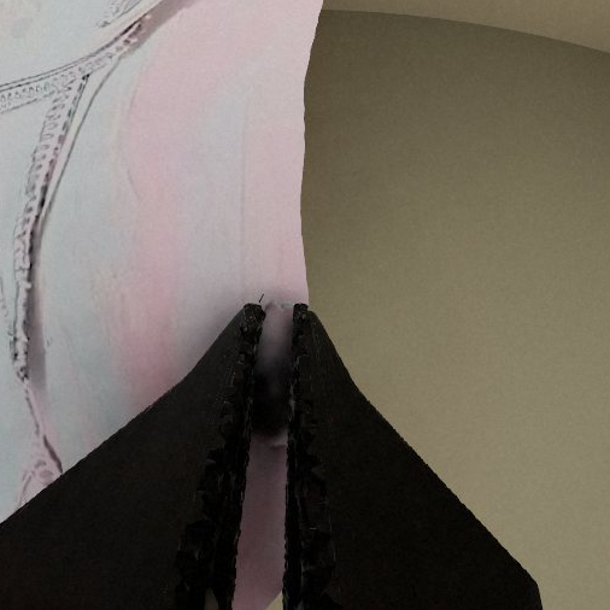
Assess if the spot at pixel [207, 305] is at a larger distance from the camera than the spot at pixel [244, 457]. (yes/no)
Answer: Yes
What's the as-the-crow-flies distance from the spot at pixel [195, 330] to the spot at pixel [7, 510] in centimetres? Use a full sentence.
Answer: The distance from the spot at pixel [195, 330] to the spot at pixel [7, 510] is 10.3 cm.
Now find how far the spot at pixel [283, 92] is from the spot at pixel [64, 320]. [centimetres] Use a full sentence.
Answer: The spot at pixel [64, 320] and the spot at pixel [283, 92] are 8.5 cm apart.
Estimate the distance from the camera to the spot at pixel [64, 320]. [centimetres] Use a full sentence.
Answer: From the lens, the spot at pixel [64, 320] is about 11.1 cm away.
Where along the depth axis is the spot at pixel [195, 330], counting from the camera in centimetres? Use a full sentence.
Answer: Judging by eye, the spot at pixel [195, 330] is 10.8 cm from the camera.
how far away is the spot at pixel [7, 510] from the camera in this shot
[centimetres] Use a full sentence.
Answer: Looking through the camera, the spot at pixel [7, 510] is about 12.2 cm away.
